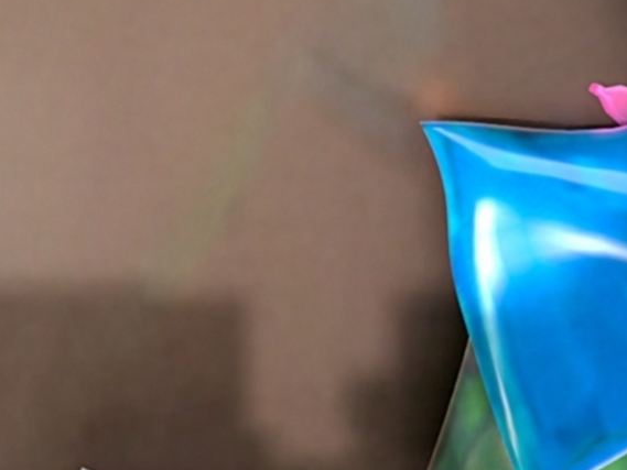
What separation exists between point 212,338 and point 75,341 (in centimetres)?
2.1

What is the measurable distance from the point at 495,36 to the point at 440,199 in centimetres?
2.6

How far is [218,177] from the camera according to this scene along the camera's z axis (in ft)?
0.738

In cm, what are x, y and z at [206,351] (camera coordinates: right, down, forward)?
(-1.6, 1.8, 22.7)

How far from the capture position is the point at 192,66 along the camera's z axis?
223mm

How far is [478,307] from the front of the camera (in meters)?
0.211

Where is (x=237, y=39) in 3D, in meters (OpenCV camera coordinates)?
(-0.011, -0.029, 0.223)

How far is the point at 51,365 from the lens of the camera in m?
0.223

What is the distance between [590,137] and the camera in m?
0.220

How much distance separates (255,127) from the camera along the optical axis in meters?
0.225

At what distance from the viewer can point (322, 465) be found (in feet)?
0.762

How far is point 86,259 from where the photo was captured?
8.75 inches

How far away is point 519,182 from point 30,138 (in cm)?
7.1

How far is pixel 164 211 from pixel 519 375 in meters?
0.058

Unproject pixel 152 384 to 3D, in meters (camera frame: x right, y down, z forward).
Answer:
(-0.025, 0.023, 0.226)

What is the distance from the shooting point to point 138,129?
0.728 feet
